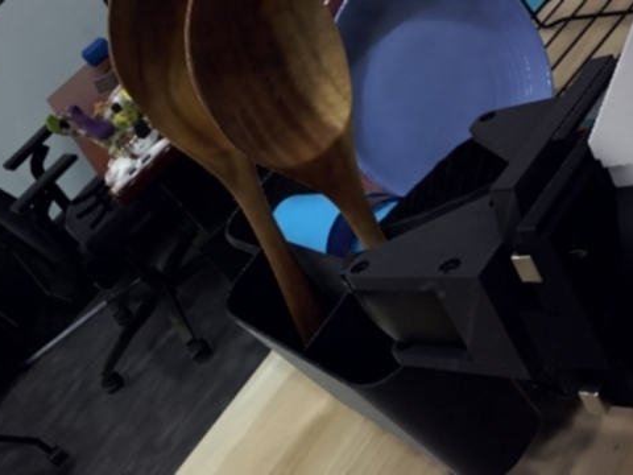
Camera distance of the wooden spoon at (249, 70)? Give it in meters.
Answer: 0.258 m
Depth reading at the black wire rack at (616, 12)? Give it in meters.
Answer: 0.603 m
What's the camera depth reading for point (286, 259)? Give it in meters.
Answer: 0.387 m
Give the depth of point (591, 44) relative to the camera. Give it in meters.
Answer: 0.611 m
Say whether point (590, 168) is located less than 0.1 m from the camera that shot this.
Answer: Nope
